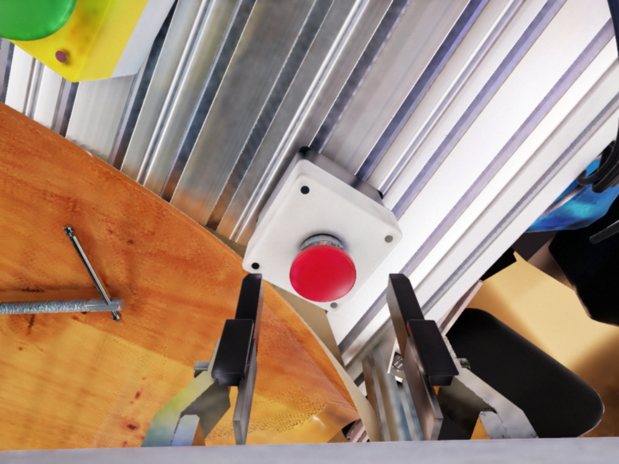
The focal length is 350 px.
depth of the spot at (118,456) 8.6 centimeters
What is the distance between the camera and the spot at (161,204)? 25.4 centimeters
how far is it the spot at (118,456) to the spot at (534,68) 28.5 centimeters
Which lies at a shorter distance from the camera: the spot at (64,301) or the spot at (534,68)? the spot at (534,68)
